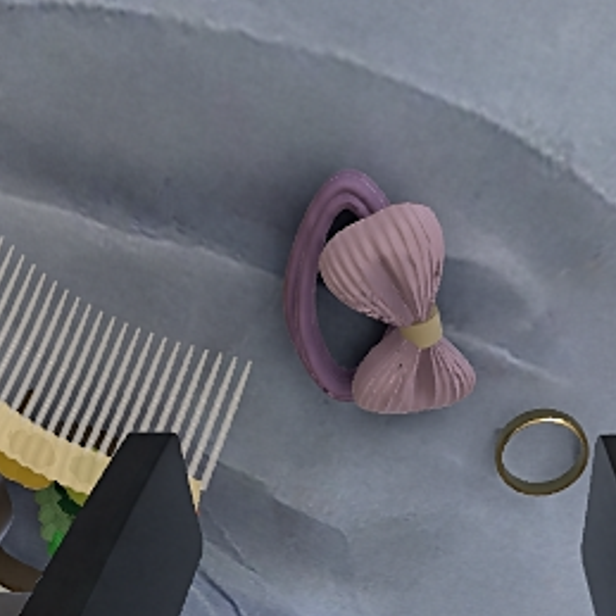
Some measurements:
Give the 3D distance separating the point at (x=24, y=258) and the purple bow hair tie @ (x=384, y=284).
(A) 46 mm (B) 88 mm
B

i need the depth for the point at (x=139, y=583)
(A) 154 mm (B) 77 mm
B

Find the depth of the point at (x=272, y=569).
(A) 650 mm (B) 181 mm (C) 343 mm
B

What's the z-distance of the purple bow hair tie @ (x=384, y=284) from the camera?
(A) 89 mm (B) 129 mm
B

